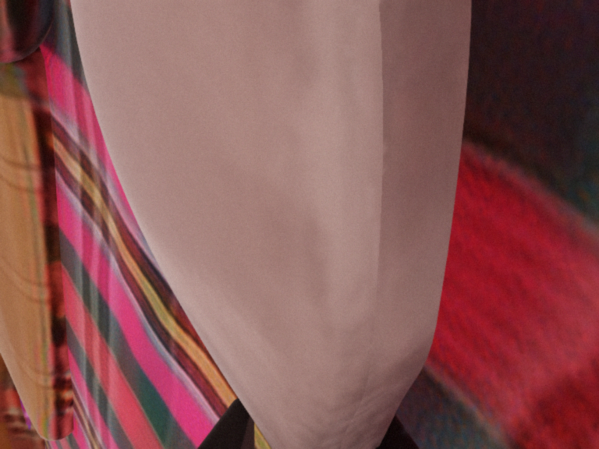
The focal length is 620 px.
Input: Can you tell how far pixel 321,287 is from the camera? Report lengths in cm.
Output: 4.3
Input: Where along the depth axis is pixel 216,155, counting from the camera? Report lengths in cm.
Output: 4.8
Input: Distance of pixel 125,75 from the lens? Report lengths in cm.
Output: 6.1
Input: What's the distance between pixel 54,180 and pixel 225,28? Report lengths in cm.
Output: 44.9
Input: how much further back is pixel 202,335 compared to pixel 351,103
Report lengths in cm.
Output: 5.2
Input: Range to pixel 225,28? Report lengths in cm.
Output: 4.0
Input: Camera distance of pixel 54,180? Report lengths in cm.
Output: 45.3
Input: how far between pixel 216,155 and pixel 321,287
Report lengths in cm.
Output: 1.3
